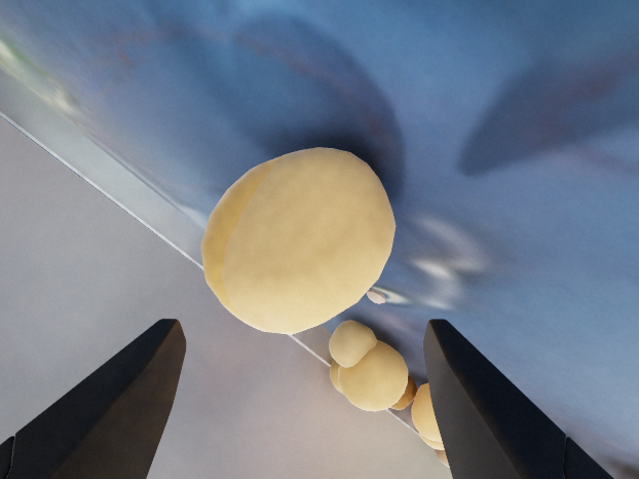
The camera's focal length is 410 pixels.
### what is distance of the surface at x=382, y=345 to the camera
212 mm.

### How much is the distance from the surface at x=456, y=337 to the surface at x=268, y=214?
48 mm.

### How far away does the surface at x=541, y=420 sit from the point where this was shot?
65 mm.

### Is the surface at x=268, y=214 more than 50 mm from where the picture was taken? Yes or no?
Yes.

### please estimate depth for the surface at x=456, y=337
87 mm.

